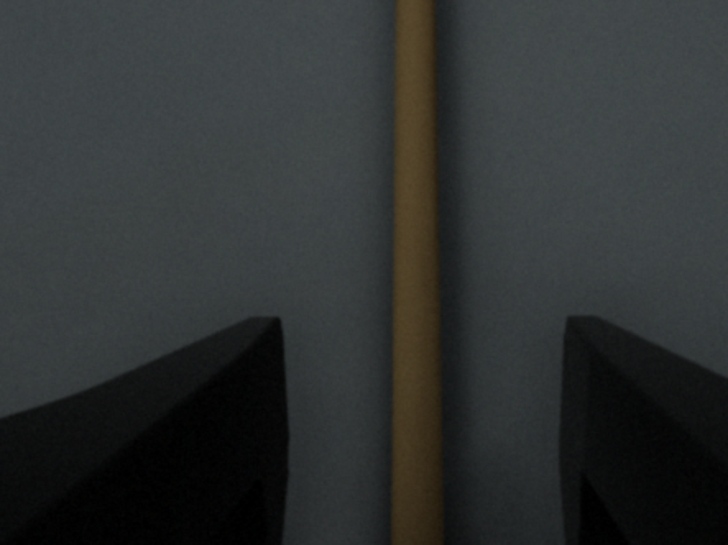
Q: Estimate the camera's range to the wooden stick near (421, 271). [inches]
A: roughly 5.1 inches
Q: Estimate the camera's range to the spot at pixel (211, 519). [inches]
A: roughly 3.1 inches
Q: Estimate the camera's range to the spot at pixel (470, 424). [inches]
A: roughly 5.0 inches
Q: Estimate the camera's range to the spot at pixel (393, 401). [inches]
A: roughly 4.9 inches
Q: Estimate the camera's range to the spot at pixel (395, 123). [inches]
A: roughly 5.5 inches
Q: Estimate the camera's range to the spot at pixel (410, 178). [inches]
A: roughly 5.3 inches
